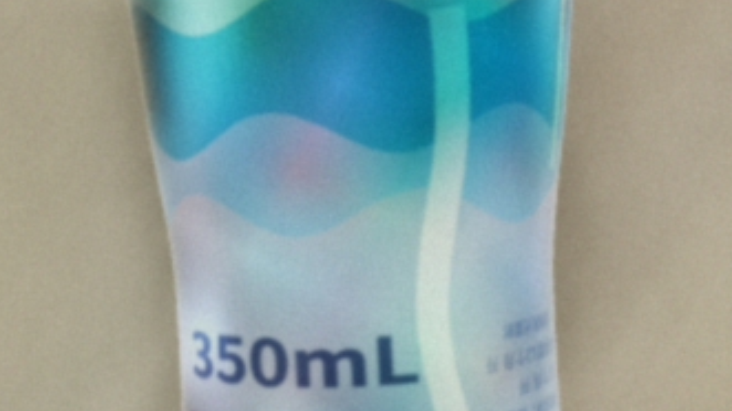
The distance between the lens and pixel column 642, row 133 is 8.0in.
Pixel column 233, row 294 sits 6.0in from the camera.
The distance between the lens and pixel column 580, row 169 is 8.0in.
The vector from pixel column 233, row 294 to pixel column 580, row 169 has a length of 2.9in.
